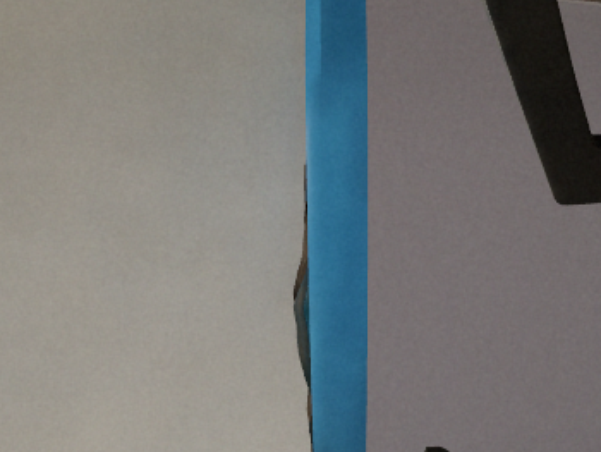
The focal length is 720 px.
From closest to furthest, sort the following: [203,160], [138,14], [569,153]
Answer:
[569,153], [138,14], [203,160]

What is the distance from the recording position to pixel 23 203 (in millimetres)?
275

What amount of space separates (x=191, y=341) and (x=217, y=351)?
1.2 cm

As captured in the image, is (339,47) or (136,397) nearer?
(339,47)

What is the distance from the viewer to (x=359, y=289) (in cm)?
14.6

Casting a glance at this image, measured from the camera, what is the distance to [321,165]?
14.1 centimetres

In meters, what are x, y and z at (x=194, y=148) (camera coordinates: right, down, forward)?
(-0.038, -0.028, 0.262)

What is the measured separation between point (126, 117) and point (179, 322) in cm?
8.8

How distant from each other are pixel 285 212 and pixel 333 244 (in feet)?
0.423

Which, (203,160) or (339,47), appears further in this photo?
(203,160)

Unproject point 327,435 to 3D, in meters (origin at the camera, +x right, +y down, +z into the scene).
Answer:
(0.006, 0.047, 0.160)

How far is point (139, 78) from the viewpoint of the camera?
0.251m

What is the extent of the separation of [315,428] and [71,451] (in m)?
0.210

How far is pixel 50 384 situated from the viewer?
1.031ft

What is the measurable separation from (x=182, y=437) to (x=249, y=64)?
0.568 feet

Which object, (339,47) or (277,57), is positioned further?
(277,57)

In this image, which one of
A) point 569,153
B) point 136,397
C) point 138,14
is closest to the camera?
point 569,153

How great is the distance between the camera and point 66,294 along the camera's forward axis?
0.293 meters

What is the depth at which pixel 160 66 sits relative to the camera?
0.815 ft

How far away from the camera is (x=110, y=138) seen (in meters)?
0.261

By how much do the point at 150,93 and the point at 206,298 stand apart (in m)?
0.085

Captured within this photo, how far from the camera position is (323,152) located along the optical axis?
0.460 ft

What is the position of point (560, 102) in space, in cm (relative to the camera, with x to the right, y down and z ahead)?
(4.6, -2.2, 12.8)
